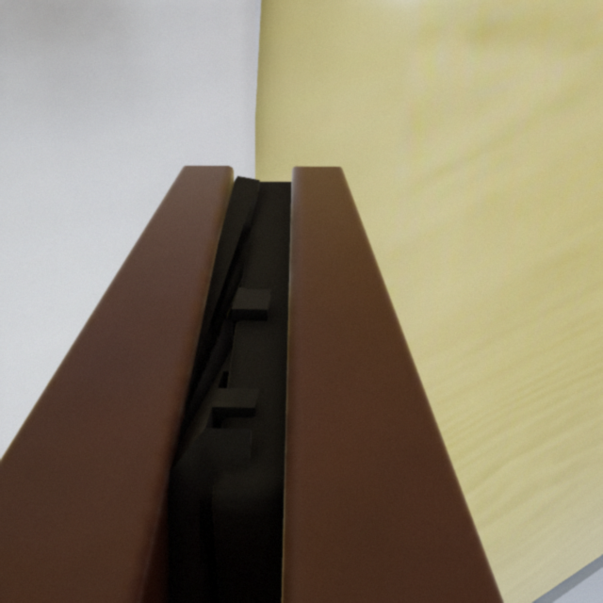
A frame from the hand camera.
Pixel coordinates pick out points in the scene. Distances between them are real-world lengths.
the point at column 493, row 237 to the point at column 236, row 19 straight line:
10.2 cm.
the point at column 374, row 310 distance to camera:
4.0 cm.
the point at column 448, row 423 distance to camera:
23.6 cm.
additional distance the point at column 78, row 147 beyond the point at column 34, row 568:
9.3 cm.
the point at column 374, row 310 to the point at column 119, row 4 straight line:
8.8 cm.
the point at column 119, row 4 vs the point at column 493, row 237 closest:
The point at column 119, row 4.
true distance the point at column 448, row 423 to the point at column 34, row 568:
22.1 cm.
